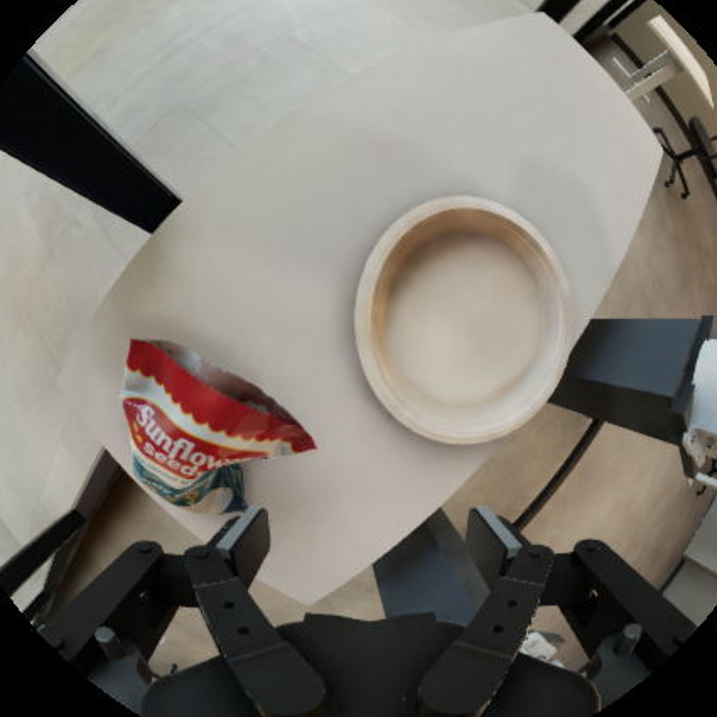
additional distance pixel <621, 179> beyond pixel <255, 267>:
3.7 cm.
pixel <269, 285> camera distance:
24.0 cm.
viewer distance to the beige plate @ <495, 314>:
26.3 cm.
